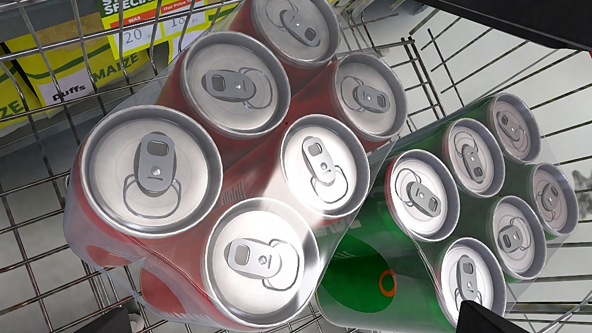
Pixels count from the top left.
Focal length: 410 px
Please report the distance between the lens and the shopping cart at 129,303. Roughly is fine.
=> approximately 0.66 m
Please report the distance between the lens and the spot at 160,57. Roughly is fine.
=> approximately 0.62 m
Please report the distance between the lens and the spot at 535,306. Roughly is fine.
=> approximately 0.39 m
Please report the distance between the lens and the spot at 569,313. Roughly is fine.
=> approximately 0.35 m
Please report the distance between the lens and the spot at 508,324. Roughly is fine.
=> approximately 0.09 m
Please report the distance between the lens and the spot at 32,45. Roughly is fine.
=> approximately 0.43 m
